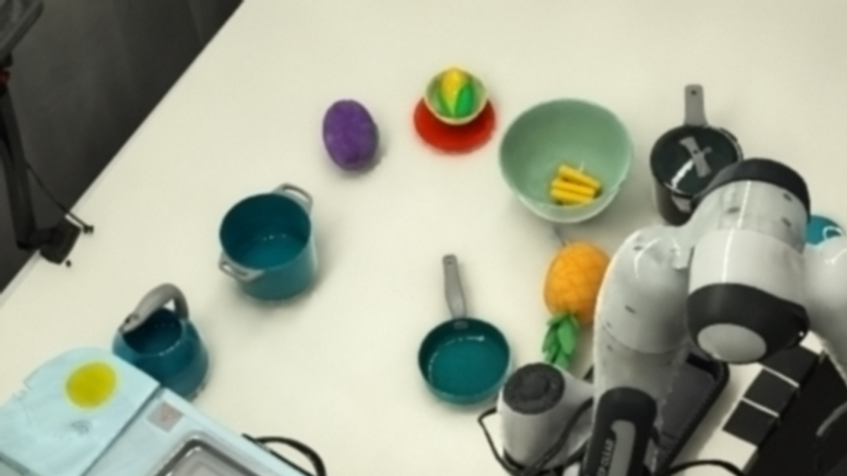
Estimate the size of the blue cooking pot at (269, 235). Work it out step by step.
Real span ≈ 13.3 cm
Edges: (262, 194), (270, 302)
Apparent span = √((270 - 262)² + (302 - 194)²) = 108 px
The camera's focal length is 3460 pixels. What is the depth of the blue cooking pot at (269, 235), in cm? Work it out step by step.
Depth = focal length × real span / apparent span = 3460 × 13.3 / 108 = 426.1 cm
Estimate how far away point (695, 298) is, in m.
3.406
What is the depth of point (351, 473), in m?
4.154
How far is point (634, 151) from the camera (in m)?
4.367
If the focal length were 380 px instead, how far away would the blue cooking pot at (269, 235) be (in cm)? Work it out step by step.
Depth = focal length × real span / apparent span = 380 × 13.3 / 108 = 46.8 cm
